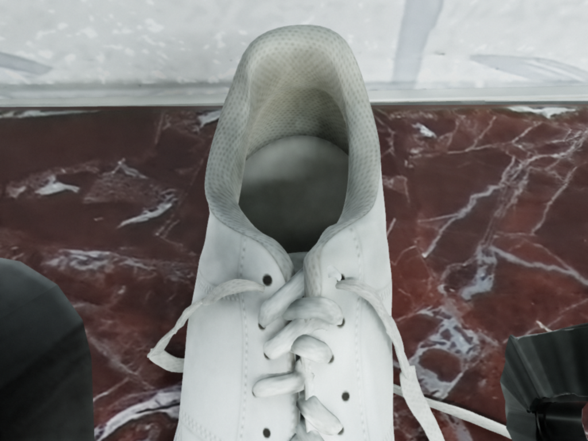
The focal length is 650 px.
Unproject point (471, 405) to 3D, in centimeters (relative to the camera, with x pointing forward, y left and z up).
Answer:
(30.6, -8.3, -8.7)

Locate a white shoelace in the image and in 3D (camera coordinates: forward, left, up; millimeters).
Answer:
[158, 351], at (293, 61, -59)

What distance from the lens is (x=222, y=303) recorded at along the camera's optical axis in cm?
23.8

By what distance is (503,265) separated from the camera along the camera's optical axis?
1.148ft

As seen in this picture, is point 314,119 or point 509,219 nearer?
point 314,119

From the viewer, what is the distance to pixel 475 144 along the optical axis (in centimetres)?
39.8

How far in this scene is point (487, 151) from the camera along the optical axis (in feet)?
1.296

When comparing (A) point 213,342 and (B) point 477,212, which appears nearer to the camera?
(A) point 213,342

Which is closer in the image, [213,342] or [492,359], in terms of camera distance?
[213,342]

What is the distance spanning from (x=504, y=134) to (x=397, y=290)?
0.134m

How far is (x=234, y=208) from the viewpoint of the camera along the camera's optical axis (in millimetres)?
248

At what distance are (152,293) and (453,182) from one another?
18.3 cm

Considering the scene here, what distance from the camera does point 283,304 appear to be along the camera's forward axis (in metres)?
0.214

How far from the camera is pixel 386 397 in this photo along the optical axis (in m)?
0.238

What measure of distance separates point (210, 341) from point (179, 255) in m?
0.115

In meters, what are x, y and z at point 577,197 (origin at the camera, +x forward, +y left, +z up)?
(0.376, -0.164, 0.013)

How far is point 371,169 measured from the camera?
9.99 inches

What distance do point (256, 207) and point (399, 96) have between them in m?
0.187
